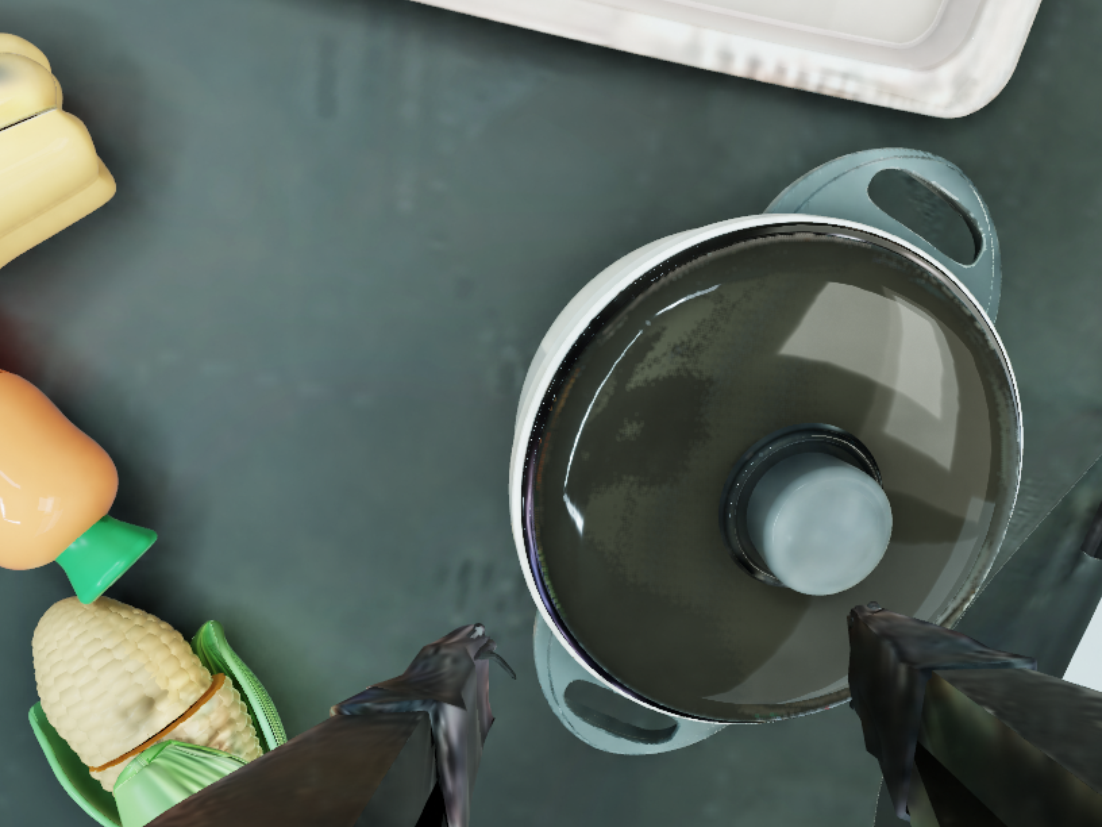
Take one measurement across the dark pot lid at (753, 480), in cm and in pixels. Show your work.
Physical size ≈ 10.9 cm
Endpoints: (556, 626), (981, 313)
Apparent size = √((981 − 556)² + (626 − 313)²) = 528 px
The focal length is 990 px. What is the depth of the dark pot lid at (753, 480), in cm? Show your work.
Depth = focal length × physical size ÷ apparent size = 990 × 10.9 ÷ 528 = 20.4 cm
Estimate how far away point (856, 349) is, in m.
0.20
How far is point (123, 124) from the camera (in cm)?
21.6
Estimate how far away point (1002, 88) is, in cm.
24.1
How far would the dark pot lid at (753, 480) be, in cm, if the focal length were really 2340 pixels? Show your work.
Depth = focal length × physical size ÷ apparent size = 2340 × 10.9 ÷ 528 = 48.3 cm
